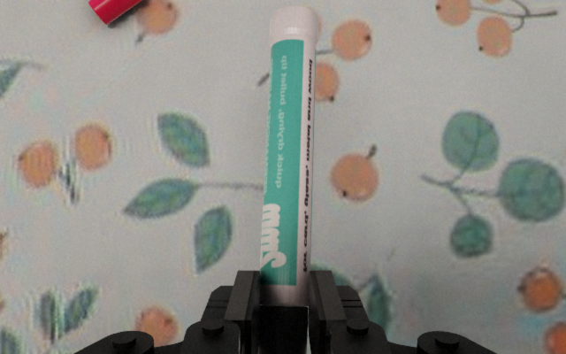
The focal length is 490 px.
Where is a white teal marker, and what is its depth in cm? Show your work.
Pixel: (285, 260)
Edge pixels: (283, 306), (295, 5)
Size in the image = √((295 − 283)² + (306 − 5)²) = 301 px
True size ≈ 10.0 cm
Distance from the camera = focal length × true size ÷ size in the image = 490 × 10.0 ÷ 301 = 16.3 cm
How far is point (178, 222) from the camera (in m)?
0.252
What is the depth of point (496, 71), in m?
0.259
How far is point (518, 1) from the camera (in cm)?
26.2
